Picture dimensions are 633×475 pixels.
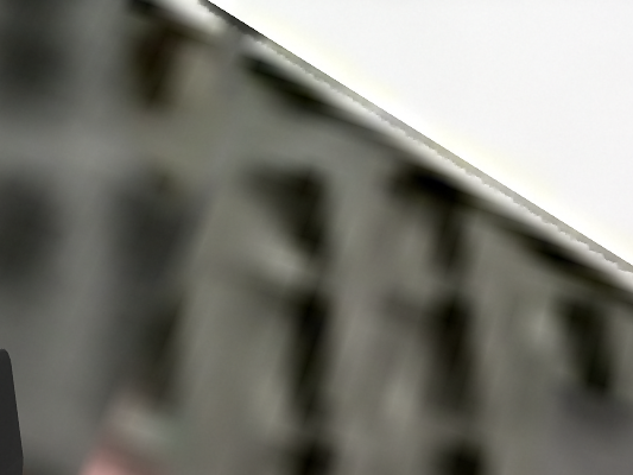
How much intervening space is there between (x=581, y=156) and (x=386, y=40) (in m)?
0.05

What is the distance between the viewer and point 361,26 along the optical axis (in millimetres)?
211

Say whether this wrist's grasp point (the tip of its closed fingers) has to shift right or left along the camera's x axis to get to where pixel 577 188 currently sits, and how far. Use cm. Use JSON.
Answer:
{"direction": "right", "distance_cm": 5.7}

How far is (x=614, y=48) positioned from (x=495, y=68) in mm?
32

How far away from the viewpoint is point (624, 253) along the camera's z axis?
0.652ft

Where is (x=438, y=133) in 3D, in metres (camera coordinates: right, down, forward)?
(0.029, -0.024, 0.204)

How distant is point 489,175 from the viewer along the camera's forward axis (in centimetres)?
20.2

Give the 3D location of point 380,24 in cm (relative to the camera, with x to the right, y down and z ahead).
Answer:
(1.6, -5.2, 21.2)

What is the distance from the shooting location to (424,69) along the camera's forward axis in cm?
20.9

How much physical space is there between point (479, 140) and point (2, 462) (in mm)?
145

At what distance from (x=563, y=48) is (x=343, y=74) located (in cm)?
5.6

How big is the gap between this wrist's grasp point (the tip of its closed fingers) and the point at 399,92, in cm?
13.0

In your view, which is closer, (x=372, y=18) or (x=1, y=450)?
(x=1, y=450)

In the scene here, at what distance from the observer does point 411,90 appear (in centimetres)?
20.7

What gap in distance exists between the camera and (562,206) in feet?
0.66

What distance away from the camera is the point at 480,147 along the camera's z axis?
204 mm

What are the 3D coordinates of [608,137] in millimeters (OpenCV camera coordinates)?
(70, -24, 208)

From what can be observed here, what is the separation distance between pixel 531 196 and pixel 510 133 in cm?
1.6

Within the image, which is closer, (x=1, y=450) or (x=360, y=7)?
(x=1, y=450)

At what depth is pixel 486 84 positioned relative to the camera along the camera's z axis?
20.9 centimetres

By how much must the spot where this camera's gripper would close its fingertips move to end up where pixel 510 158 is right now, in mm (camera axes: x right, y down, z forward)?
(41, -36, 115)

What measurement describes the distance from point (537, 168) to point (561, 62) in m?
0.03

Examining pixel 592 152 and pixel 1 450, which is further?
pixel 592 152

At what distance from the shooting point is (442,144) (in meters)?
0.20
